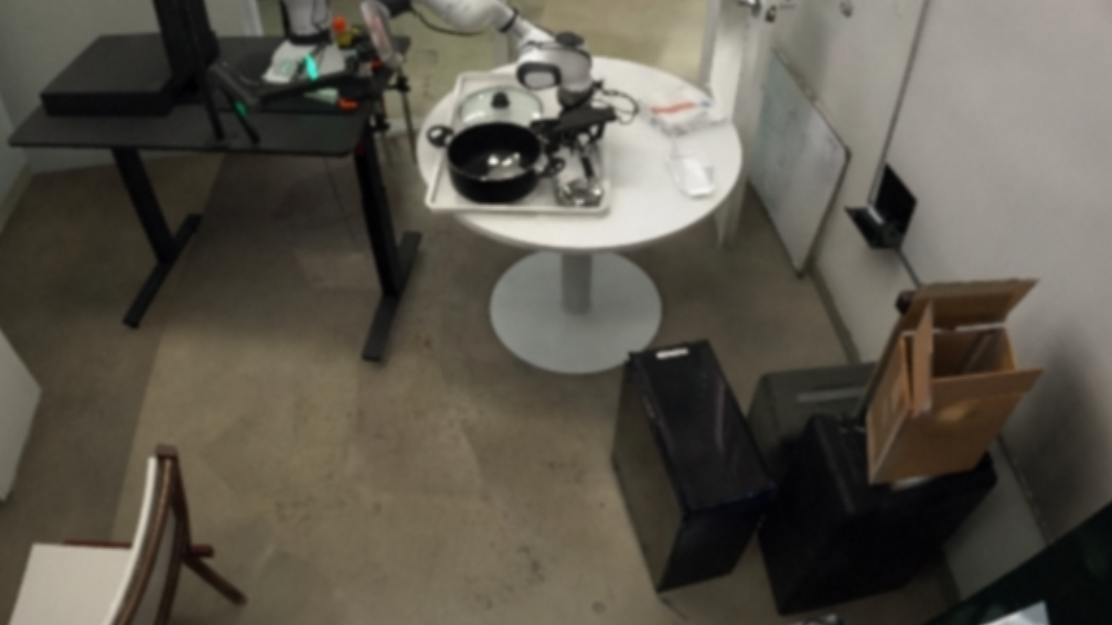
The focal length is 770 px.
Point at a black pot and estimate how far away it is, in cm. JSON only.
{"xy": [463, 153], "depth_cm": 199.4}
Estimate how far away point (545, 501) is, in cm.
207.7
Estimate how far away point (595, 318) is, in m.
2.571
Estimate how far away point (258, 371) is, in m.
2.361
